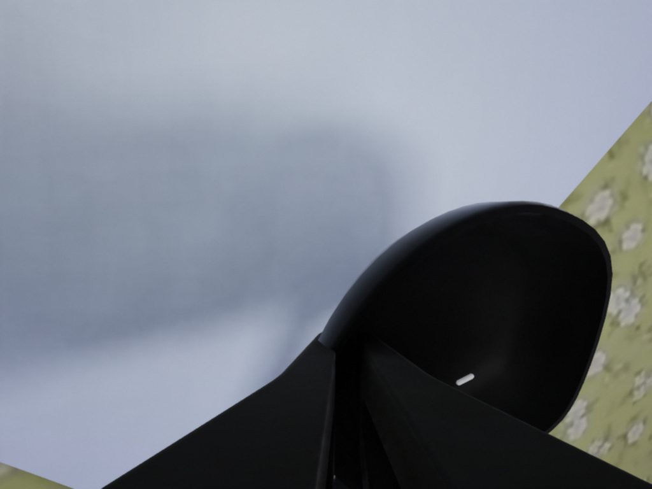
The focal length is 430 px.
- distance camera to the surface at (628, 105): 201 millimetres.
- depth diff the surface at (394, 290) - the surface at (349, 335): 22 millimetres.
- the surface at (67, 263) to the surface at (394, 290) straight line: 99 millimetres.
- depth reading for the surface at (67, 263): 129 millimetres.
- estimated 3D distance, the surface at (600, 2) to the surface at (222, 69): 157 millimetres.
- farther-by the surface at (65, 481) vs the surface at (222, 69): 21 millimetres.
